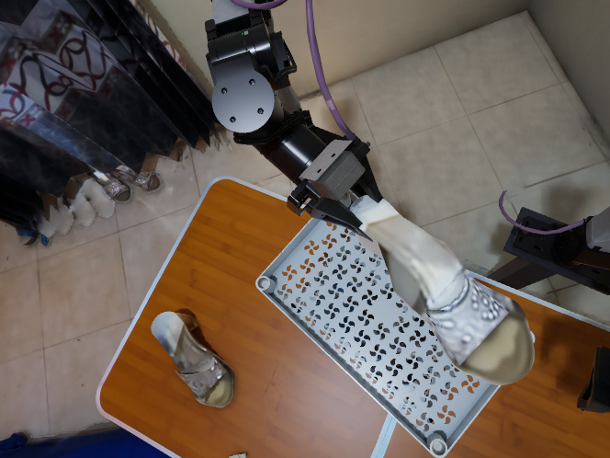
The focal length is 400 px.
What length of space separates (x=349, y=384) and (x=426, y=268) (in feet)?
1.544

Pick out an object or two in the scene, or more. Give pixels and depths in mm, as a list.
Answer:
- sandal [437, 283]: 433 mm
- perforated tray [379, 309]: 556 mm

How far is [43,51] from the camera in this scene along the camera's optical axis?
1.177 meters

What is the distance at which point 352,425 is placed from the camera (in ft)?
2.595

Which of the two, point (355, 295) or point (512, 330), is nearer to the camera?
point (512, 330)

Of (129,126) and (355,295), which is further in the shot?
(129,126)

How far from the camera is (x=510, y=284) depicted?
3.652 ft

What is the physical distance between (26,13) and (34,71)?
0.204 m

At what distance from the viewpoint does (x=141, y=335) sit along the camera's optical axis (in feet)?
3.039

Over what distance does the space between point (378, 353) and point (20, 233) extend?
1.921 metres

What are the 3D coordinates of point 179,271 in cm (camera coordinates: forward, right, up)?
(95.3, -29.3, -10.0)

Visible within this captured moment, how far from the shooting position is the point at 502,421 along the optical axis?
29.26 inches

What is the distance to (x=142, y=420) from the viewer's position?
872mm

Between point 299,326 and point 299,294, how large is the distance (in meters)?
0.057

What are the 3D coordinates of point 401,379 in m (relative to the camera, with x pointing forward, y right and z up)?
(0.526, 0.128, -0.199)

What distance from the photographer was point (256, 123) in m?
0.362

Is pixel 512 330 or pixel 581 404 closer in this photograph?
pixel 512 330

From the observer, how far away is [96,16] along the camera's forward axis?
114.6 cm
